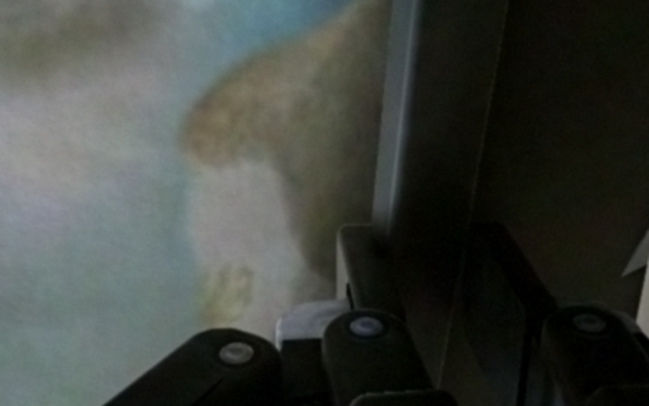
depth reading for pixel <59, 360> = 0.166 meters
closer one (pixel <614, 62>, pixel <383, 315>) = pixel <383, 315>
nearer to lens (pixel <328, 264> / pixel <289, 38>) = pixel <289, 38>
measured depth of pixel <65, 365> = 0.167 meters
sensor-to-pixel <639, 83> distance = 0.180 meters
